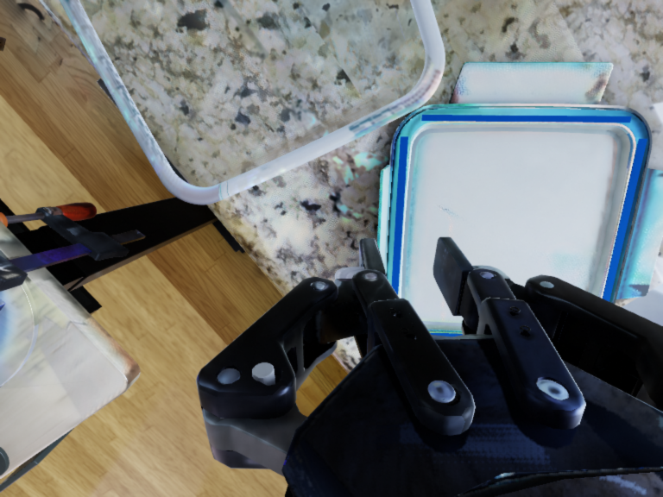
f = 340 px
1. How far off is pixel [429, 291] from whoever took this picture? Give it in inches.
10.3 in.
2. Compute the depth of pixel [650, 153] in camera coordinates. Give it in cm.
22.8 cm.
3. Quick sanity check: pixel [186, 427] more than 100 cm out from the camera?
Yes.
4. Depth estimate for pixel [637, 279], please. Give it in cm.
25.5 cm.
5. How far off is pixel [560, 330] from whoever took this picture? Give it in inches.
4.8 in.
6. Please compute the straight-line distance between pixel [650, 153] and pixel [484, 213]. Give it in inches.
4.4 in.
